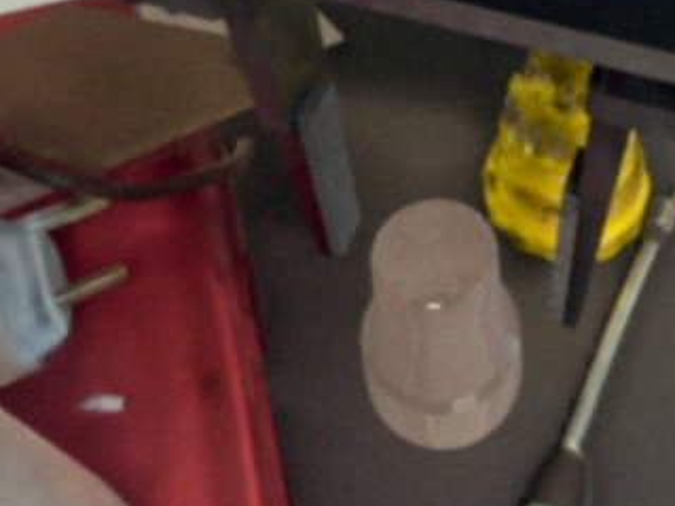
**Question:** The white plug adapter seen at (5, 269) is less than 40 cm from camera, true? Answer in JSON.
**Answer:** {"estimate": true}

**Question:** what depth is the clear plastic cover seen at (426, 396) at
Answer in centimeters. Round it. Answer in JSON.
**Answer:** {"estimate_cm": 24}

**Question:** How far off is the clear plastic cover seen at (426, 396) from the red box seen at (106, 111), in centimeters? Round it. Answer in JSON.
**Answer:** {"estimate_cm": 11}

